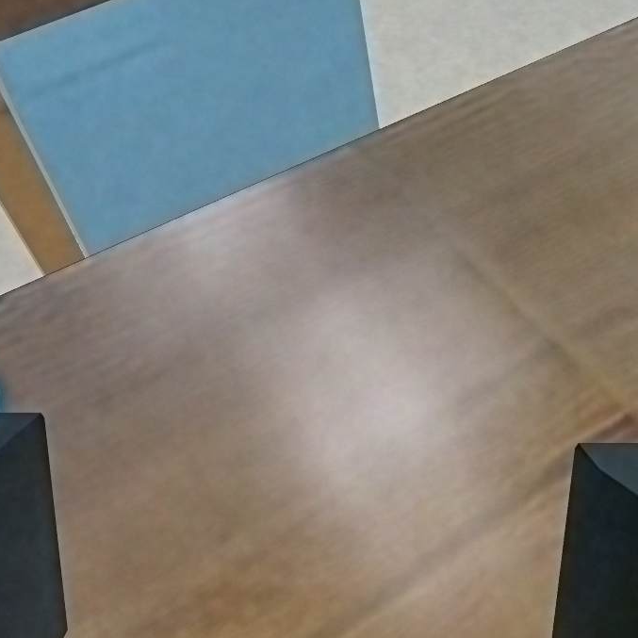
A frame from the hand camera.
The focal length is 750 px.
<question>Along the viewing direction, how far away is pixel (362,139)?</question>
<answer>It's 0.297 m away.</answer>
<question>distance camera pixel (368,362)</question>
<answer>The depth is 0.250 m.</answer>
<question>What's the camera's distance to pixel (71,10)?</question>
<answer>It's 0.207 m away.</answer>
